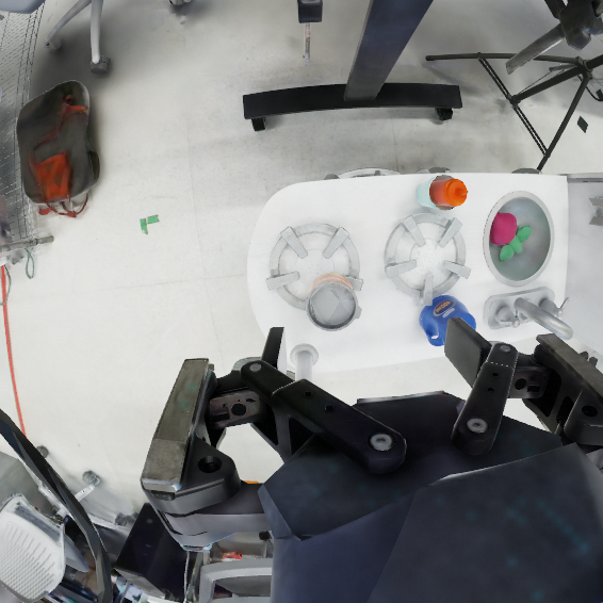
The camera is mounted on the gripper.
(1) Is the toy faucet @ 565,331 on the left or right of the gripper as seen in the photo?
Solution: Right.
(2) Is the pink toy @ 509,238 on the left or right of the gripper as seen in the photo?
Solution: Right.
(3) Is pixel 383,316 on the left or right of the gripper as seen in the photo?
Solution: Right.
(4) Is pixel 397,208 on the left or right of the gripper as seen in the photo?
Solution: Right.
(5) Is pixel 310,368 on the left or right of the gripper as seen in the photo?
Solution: Left.
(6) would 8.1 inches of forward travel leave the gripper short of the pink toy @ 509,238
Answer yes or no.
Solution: Yes.
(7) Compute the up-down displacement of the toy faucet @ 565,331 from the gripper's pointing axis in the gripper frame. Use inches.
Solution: 3.1 inches down.
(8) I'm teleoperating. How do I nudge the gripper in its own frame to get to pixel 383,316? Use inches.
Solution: 3.3 inches right, 4.4 inches down, 11.5 inches forward.
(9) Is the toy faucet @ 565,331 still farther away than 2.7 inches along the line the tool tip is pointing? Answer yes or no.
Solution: Yes.
